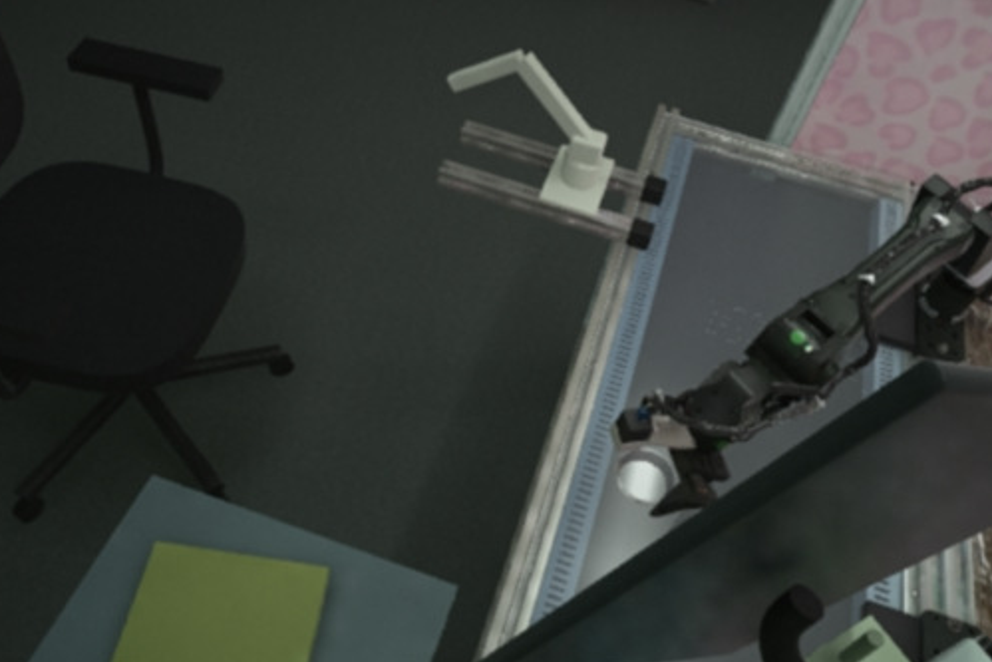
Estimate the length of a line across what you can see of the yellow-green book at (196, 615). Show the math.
Real size ≈ 21.1 cm
Edges: (131, 606), (315, 634)
Apparent size = √((315 - 131)² + (634 - 606)²) = 186 px
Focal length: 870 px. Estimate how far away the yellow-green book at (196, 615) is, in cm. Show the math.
Distance = focal length · real size / apparent size = 870 · 21.1 / 186 = 98.7 cm
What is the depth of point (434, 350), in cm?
213.0
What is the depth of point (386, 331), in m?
2.150
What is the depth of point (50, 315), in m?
1.203
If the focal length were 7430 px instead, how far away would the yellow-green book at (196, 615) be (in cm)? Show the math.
Distance = focal length · real size / apparent size = 7430 · 21.1 / 186 = 842.9 cm
